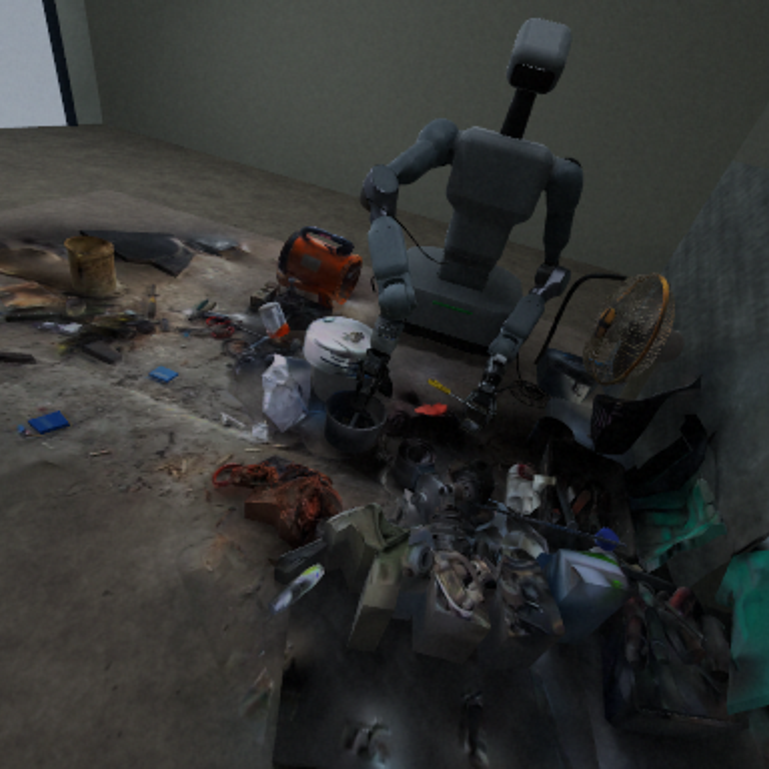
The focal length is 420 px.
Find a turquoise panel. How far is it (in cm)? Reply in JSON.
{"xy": [765, 615], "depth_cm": 77.4}
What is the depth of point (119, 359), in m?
1.295
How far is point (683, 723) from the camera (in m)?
0.740
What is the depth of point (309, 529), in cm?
93.0
